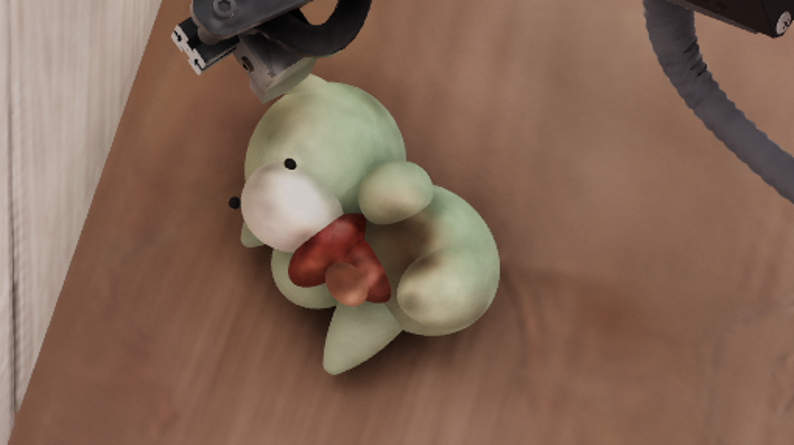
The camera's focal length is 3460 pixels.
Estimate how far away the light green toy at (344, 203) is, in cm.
77.6
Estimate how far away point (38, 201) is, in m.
0.746
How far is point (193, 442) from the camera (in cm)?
77.2
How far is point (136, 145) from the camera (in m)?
0.808
